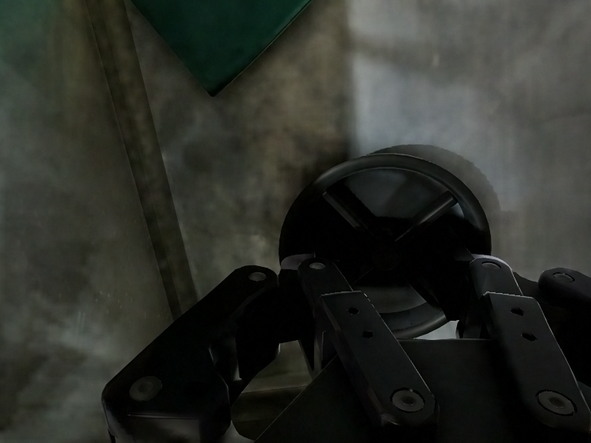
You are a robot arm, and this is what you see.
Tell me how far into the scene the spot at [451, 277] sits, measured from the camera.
Its depth is about 13.7 centimeters.
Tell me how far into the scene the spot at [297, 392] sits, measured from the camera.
Its depth is about 21.5 centimeters.
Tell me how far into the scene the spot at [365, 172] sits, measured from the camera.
Its depth is about 16.4 centimeters.
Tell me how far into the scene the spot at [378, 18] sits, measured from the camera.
Its depth is about 15.5 centimeters.
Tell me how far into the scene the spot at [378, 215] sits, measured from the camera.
Its depth is about 17.3 centimeters.
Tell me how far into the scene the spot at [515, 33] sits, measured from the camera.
Its depth is about 15.8 centimeters.
